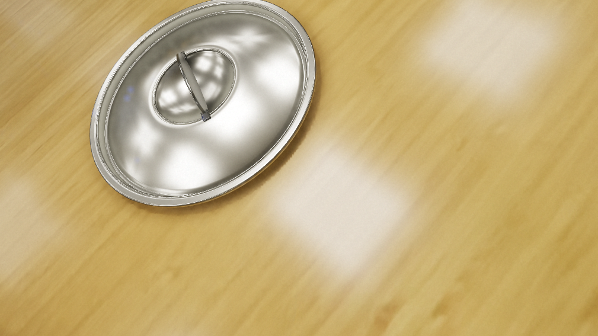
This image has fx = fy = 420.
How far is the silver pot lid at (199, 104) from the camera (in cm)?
20.2
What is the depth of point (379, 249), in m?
0.153
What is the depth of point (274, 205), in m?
0.174
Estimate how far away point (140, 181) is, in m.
0.197
